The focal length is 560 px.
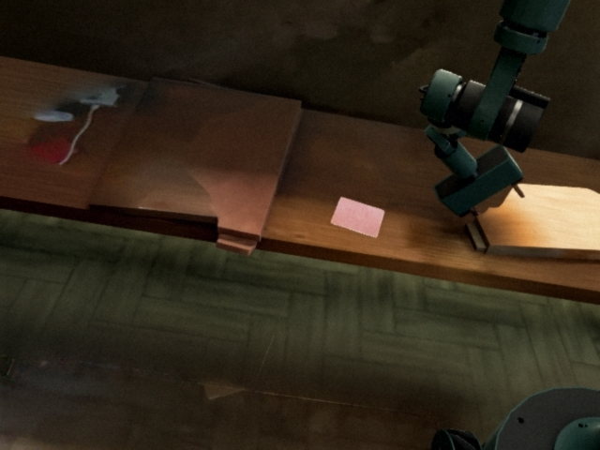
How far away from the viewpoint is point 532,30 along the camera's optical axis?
1.984 feet

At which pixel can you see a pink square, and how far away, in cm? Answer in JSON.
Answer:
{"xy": [354, 210], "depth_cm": 116.4}

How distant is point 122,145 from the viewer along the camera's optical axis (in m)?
1.172

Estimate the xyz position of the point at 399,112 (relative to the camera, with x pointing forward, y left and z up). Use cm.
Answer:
(142.7, -25.6, 29.0)

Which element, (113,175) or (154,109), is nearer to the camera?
(113,175)

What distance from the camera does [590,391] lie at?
1.066 metres

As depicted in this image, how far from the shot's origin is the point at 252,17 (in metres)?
1.286

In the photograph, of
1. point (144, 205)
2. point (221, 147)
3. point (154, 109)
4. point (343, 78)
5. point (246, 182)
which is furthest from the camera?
point (343, 78)

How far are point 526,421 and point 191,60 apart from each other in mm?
1075

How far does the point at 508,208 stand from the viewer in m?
1.211

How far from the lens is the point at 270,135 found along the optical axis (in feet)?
4.144

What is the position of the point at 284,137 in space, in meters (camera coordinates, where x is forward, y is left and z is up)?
(1.264, 0.035, 0.199)

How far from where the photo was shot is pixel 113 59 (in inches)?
54.23

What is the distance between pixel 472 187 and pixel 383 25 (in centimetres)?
45.9

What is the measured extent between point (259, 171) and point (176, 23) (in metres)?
0.439

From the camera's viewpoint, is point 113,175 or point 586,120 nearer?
point 113,175

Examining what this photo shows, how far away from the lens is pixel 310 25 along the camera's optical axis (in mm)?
1291

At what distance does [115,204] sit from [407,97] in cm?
76.6
